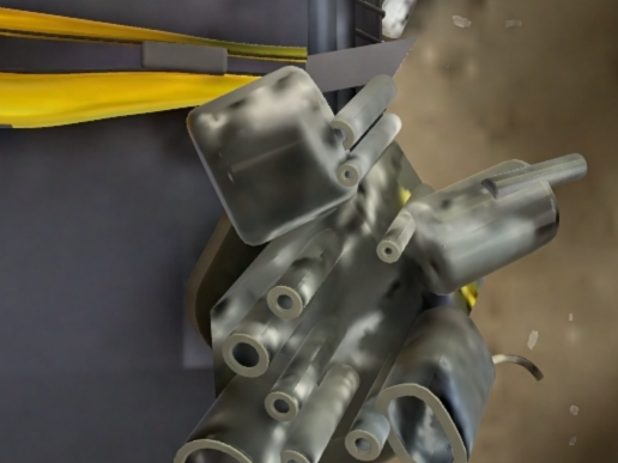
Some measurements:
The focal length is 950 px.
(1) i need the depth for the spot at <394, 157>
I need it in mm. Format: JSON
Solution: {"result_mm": 188}
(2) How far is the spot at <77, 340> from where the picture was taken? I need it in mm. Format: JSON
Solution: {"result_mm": 211}
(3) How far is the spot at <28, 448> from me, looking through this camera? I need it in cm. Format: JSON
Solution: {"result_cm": 21}
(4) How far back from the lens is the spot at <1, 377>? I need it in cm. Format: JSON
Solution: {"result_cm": 21}
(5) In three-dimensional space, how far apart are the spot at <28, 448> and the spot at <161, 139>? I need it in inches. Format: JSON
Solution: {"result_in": 3}
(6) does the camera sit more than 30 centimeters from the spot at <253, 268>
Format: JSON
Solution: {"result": false}
